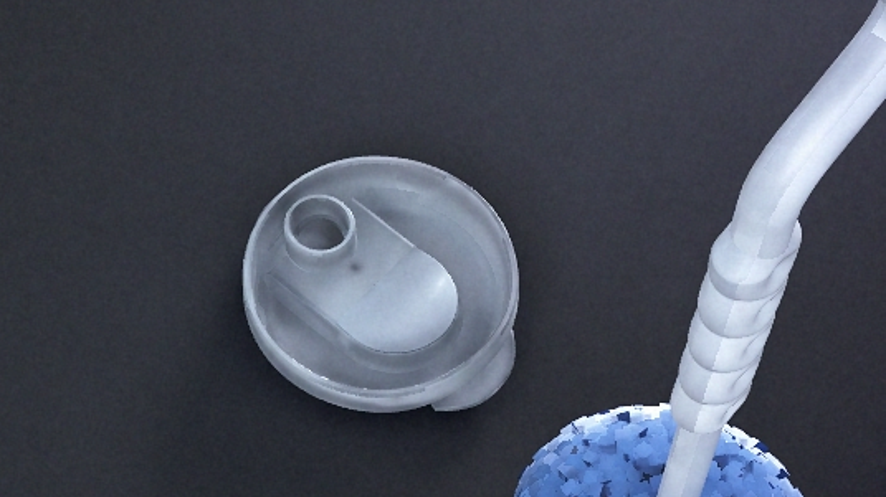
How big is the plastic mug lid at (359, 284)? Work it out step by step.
Real span ≈ 8.5 cm
Edge pixels: (243, 284), (518, 284)
Span in the image = 518 - 243 = 275 px
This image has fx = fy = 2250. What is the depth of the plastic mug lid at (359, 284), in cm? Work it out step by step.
Depth = focal length * real span / span in the image = 2250 * 8.5 / 275 = 69.5 cm
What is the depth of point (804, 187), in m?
0.31
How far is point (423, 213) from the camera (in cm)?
72.6
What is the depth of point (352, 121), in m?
0.75
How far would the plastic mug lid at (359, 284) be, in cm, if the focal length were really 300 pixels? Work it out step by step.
Depth = focal length * real span / span in the image = 300 * 8.5 / 275 = 9.3 cm
